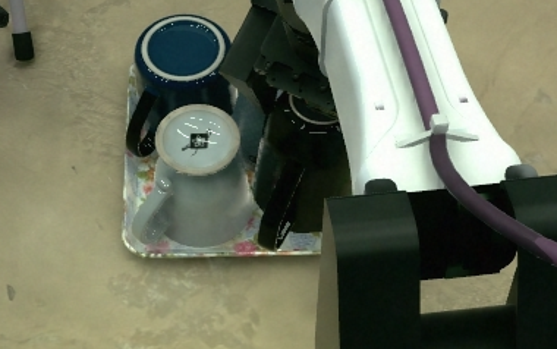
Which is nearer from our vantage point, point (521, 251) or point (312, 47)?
point (521, 251)

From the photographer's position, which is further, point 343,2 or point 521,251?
point 343,2

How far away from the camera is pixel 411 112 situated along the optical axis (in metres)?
0.394

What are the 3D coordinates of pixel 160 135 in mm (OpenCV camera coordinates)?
(-91, -30, 797)

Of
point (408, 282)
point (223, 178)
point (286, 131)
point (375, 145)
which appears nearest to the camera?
point (408, 282)

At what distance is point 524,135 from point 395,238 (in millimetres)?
609

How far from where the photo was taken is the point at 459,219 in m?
0.377

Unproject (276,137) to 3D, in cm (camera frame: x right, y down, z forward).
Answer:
(-0.2, -2.7, 75.1)

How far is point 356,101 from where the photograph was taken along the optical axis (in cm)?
40.9

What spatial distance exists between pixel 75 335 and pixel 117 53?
0.286 metres

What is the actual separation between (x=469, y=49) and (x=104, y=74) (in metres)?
0.346

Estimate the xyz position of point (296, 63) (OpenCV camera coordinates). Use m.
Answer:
(0.012, -0.073, 0.676)

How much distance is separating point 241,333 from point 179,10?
0.344 metres

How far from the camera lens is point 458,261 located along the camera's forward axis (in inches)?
15.62

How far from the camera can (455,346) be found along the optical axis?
1.288 ft

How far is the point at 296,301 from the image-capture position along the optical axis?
836 mm

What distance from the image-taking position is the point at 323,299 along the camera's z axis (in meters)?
0.394

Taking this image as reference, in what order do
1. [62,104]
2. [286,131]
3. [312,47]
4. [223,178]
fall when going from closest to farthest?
[312,47] < [286,131] < [223,178] < [62,104]

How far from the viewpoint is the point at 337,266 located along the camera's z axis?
35.1 centimetres

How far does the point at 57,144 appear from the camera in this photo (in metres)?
0.911

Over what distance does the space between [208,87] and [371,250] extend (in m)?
0.512

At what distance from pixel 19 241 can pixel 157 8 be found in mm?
278

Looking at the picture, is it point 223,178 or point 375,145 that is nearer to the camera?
point 375,145
